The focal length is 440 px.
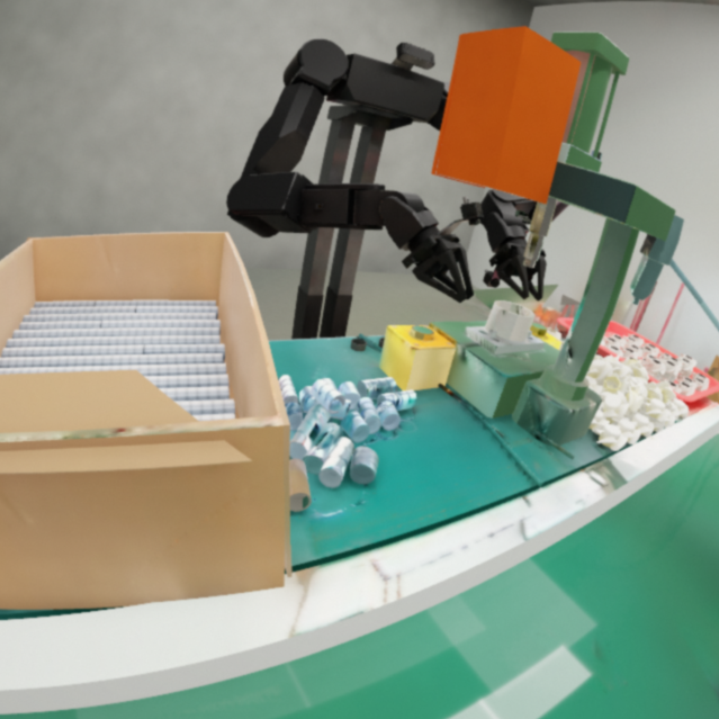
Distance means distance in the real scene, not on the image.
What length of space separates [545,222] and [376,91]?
650 millimetres

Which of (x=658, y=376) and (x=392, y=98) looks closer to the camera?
(x=658, y=376)

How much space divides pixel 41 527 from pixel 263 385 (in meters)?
0.154

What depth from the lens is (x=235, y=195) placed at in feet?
2.619

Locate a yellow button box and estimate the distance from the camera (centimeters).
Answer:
(414, 369), 51.9 centimeters

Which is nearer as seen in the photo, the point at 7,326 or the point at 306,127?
the point at 7,326

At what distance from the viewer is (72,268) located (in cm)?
47.8

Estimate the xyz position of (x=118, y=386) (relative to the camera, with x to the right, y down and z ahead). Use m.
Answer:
(-0.115, 0.012, 0.190)

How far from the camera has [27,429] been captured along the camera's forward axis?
0.543 feet

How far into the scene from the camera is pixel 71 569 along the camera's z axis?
197 millimetres

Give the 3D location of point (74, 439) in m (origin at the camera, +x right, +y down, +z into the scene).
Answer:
(-0.129, 0.034, 0.170)

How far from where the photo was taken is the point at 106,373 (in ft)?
0.625

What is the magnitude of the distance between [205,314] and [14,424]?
36.4cm

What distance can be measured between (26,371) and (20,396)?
0.753 ft

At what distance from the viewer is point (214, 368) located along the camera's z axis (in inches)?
16.25

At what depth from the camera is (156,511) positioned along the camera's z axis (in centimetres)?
20.2

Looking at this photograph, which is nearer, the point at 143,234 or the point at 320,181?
the point at 143,234

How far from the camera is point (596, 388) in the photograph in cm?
55.5
